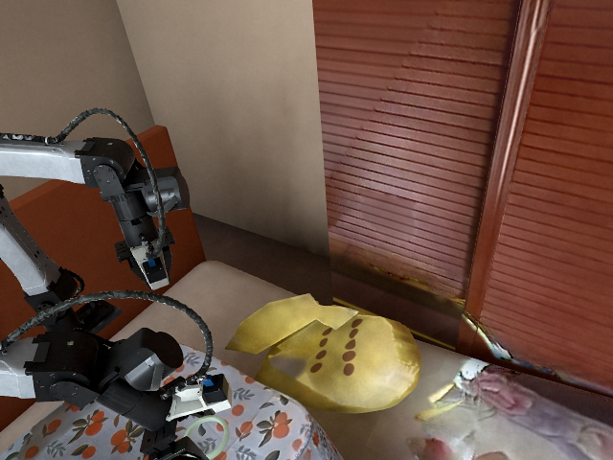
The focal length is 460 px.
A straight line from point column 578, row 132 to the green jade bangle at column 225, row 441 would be 78 cm long.
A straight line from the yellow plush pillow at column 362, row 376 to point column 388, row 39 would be 69 cm long.
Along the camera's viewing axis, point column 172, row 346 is 63 cm out.
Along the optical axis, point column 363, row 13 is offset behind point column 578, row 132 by 13 cm.
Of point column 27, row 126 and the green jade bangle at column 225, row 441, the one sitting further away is point column 27, row 126.
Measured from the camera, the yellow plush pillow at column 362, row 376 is 94 cm away.
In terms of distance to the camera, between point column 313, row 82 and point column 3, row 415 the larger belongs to point column 313, row 82.
